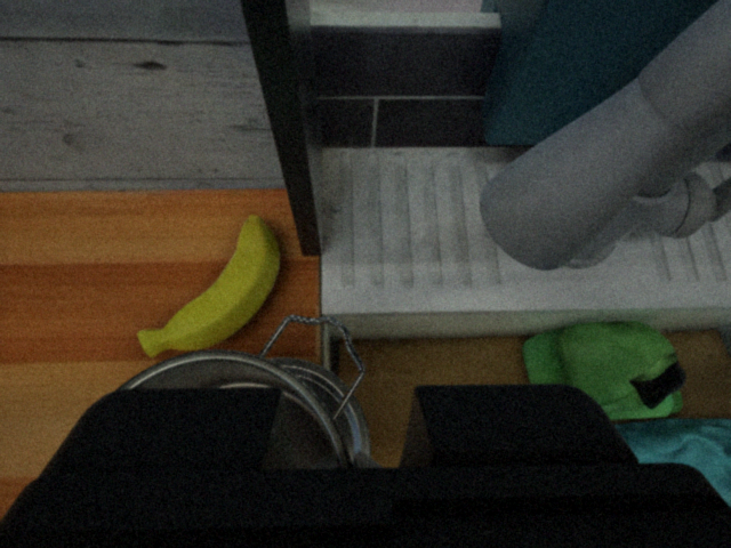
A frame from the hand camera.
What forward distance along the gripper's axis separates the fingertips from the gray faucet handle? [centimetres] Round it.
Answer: Roughly 12cm.
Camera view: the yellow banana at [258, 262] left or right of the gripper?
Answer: Left.
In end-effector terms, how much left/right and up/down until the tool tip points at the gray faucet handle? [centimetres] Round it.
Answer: Right 20cm / up 5cm.
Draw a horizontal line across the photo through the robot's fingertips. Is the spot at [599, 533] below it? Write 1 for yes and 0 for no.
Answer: 1.
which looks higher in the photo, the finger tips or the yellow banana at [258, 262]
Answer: The yellow banana at [258, 262].
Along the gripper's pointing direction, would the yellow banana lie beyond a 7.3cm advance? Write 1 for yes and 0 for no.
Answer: 1
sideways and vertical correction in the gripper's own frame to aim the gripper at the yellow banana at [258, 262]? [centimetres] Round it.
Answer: Left 5cm / up 2cm.
